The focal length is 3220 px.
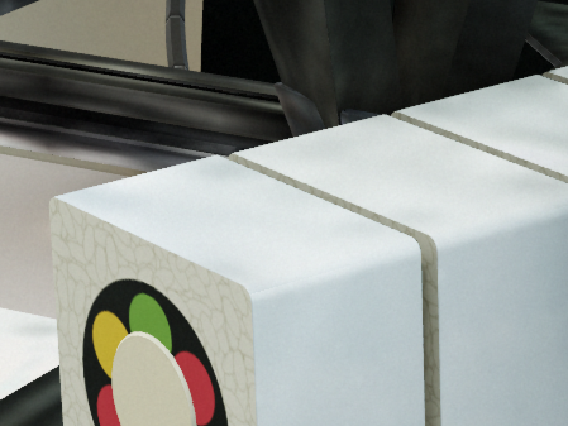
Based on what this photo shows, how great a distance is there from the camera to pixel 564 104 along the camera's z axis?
1.223 feet

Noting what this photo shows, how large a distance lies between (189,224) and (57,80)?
0.417 meters

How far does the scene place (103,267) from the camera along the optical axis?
34.3cm

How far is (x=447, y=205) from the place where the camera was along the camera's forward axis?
34.1 cm

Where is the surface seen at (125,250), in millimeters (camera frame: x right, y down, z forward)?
(-17, 4, 338)

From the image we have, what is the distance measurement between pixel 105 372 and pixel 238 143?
39.1cm

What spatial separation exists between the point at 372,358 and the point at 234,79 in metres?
0.419

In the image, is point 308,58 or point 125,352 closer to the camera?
point 125,352

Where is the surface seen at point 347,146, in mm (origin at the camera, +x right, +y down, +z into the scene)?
(7, -8, 361)

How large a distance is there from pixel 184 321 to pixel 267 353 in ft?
0.041

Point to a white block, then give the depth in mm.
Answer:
(292, 348), 325 mm

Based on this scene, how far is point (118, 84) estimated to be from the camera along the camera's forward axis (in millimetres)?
745

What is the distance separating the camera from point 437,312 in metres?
0.335

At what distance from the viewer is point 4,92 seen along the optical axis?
2.497ft

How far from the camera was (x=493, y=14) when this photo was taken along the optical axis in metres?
0.386

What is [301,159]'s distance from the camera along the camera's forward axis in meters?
0.357
